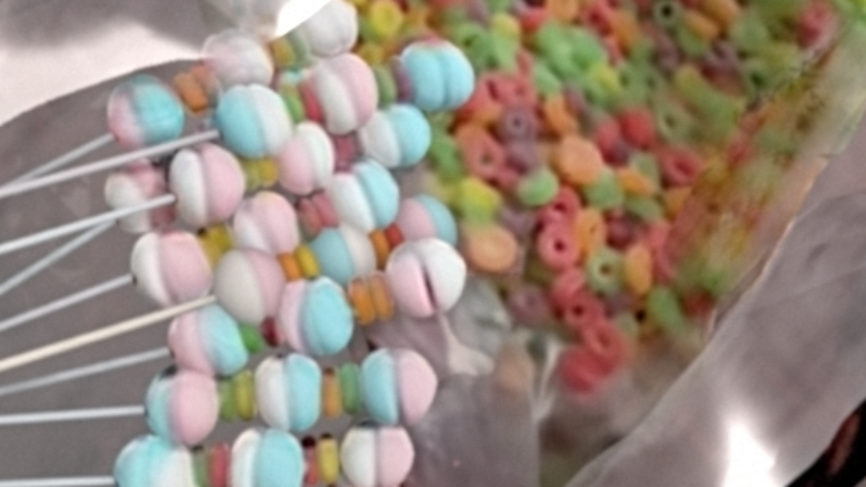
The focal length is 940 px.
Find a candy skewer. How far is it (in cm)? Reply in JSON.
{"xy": [404, 394], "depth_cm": 33.3}
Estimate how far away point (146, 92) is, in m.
0.332
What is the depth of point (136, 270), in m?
0.328
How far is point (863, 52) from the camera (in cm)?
42.4
